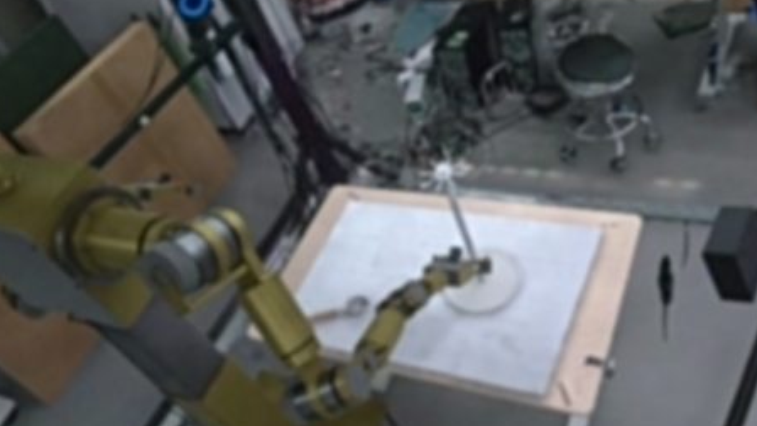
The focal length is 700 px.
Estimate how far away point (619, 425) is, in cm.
215.8
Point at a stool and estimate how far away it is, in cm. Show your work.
Location: (604, 63)
Edges: (605, 33), (611, 170)
Span in the image = √((611 − 605)² + (170 − 33)²) = 137 px
Actual span ≈ 53.0 cm
Depth = focal length × actual span / span in the image = 700 × 53.0 / 137 = 270.8 cm
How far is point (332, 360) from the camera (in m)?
2.619
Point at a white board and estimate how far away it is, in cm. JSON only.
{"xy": [490, 349], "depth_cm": 172.6}
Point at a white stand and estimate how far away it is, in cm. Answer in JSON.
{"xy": [506, 286], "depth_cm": 182.3}
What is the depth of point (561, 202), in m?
2.776
